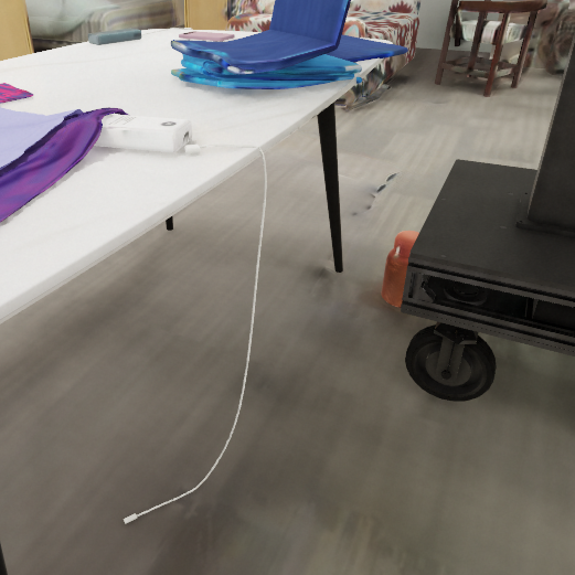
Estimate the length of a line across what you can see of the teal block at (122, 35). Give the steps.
Physical size ≈ 15.4 cm
Edges: (88, 40), (141, 33)
Size in the image = sqrt((141 - 88)^2 + (40 - 33)^2) = 53 px
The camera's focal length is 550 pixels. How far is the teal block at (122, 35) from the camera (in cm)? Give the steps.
Distance = focal length * physical size / size in the image = 550 * 15.4 / 53 = 159.8 cm
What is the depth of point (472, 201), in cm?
124.9
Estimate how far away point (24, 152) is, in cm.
74.0
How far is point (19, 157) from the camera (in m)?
0.699
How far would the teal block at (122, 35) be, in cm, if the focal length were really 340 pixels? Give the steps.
Distance = focal length * physical size / size in the image = 340 * 15.4 / 53 = 98.8 cm
